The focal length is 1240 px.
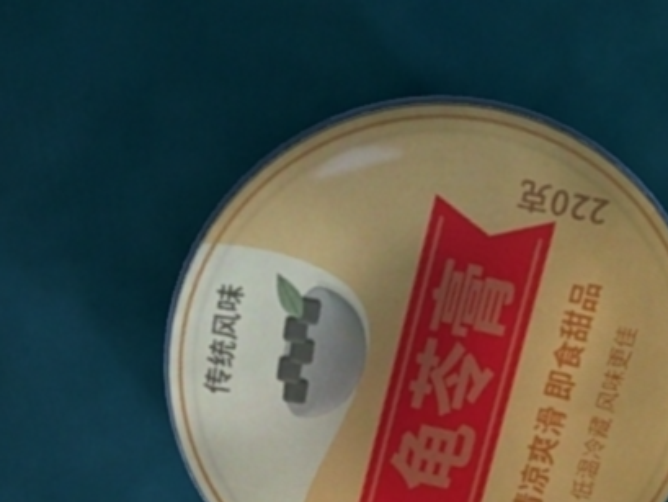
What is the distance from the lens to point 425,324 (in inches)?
6.81

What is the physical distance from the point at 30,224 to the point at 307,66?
0.057 meters

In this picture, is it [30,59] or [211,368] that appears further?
[30,59]

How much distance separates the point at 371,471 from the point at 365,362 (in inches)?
0.64

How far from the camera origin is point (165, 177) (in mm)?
220

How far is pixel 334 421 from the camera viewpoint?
176 mm

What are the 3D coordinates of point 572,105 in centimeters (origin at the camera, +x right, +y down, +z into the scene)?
(4.2, -2.5, 21.7)

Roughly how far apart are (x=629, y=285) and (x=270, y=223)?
5.0 cm

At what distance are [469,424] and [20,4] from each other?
10.7 cm

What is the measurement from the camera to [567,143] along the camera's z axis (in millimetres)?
168

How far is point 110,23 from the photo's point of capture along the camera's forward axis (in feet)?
0.706

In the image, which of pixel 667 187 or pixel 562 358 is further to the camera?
pixel 667 187

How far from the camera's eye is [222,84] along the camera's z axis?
0.711 ft

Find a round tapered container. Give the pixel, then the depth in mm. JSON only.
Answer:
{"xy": [518, 394], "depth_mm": 175}

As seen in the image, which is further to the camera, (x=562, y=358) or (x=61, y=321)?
(x=61, y=321)

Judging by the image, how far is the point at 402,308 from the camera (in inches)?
6.79

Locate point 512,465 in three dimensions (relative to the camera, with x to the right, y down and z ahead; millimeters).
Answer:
(25, 30, 177)

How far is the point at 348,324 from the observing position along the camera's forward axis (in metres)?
0.173
